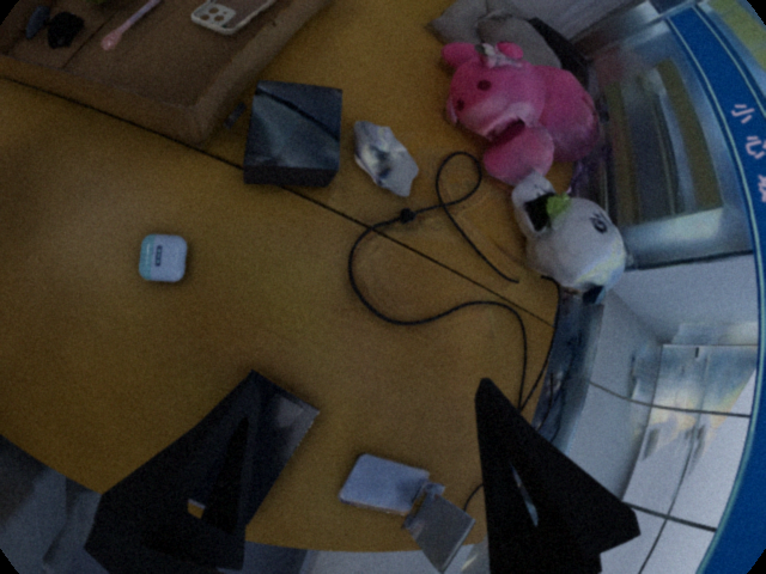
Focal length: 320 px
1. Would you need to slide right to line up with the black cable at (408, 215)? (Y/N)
Y
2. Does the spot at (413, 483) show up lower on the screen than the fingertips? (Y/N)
Y
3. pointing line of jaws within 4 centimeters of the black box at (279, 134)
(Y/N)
N
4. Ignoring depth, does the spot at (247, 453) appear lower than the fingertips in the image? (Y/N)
Y
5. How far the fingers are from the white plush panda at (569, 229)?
379 millimeters
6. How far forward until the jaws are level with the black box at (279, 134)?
228 millimeters
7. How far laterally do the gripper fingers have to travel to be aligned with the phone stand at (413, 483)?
Right 46 millimeters
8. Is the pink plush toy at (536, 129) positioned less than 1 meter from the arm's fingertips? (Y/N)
Y
